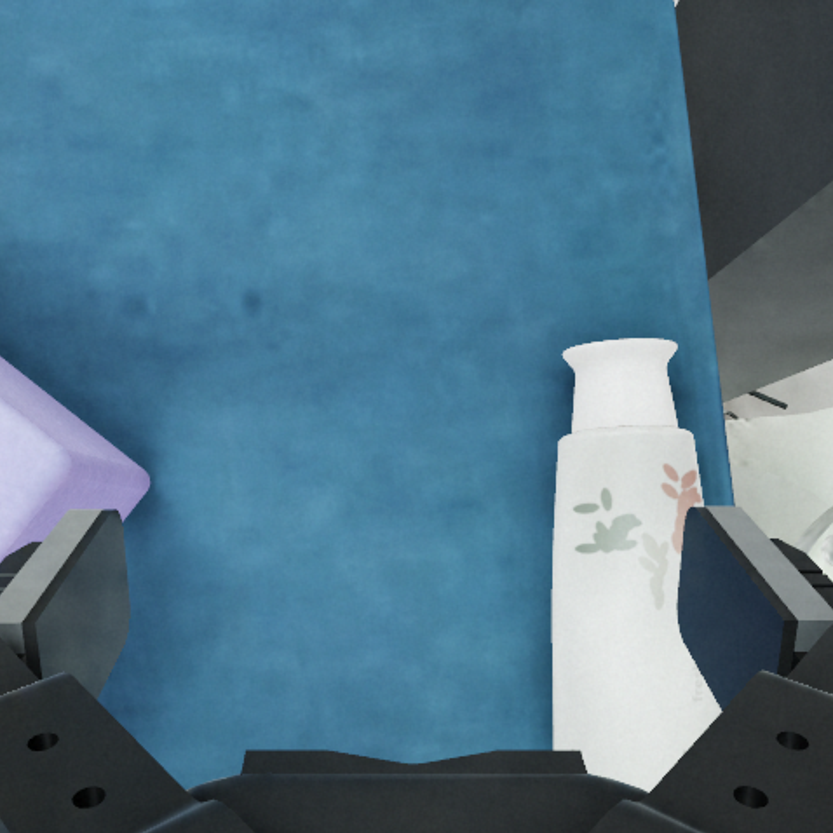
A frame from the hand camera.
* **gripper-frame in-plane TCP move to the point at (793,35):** right 13 centimeters; up 9 centimeters
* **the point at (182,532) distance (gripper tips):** 13 centimeters
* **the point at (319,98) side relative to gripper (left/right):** left
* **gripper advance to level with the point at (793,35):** 21 centimeters
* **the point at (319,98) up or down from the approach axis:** up
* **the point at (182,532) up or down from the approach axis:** down
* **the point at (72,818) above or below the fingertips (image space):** below
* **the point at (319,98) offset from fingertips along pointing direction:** 16 centimeters
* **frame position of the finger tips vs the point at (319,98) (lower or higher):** lower
